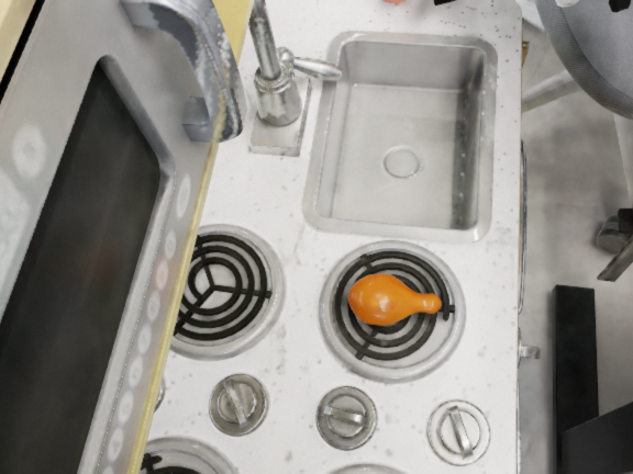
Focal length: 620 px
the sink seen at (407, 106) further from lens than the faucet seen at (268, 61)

yep

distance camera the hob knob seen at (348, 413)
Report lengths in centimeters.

about 51.1 centimetres

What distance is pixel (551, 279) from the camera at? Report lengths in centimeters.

about 113.9 centimetres

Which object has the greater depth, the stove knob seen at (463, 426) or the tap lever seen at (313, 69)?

the tap lever

